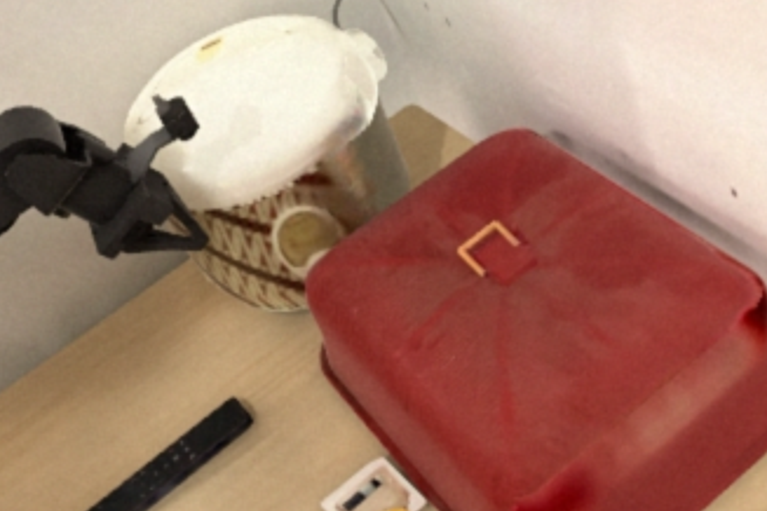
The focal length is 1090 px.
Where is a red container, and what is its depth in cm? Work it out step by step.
Position in the image: (500, 287)
Opposite edges: (408, 473), (693, 232)
Apparent size = √((693 - 408)² + (473 - 232)²) = 373 px
True size ≈ 34.1 cm
Depth = focal length × true size / apparent size = 1090 × 34.1 / 373 = 99.6 cm
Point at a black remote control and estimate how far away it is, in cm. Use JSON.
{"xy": [195, 446], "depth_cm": 110.2}
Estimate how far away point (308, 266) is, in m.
1.13
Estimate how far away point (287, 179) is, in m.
1.07
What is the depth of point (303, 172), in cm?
107.0
